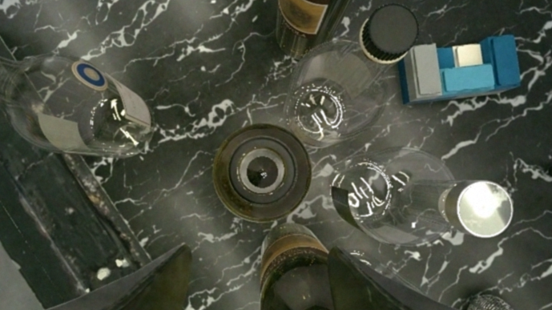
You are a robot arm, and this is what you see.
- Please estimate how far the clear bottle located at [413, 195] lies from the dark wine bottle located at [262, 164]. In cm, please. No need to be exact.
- around 19 centimetres
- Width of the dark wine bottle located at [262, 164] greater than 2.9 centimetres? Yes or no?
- yes
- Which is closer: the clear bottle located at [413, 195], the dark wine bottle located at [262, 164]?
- the clear bottle
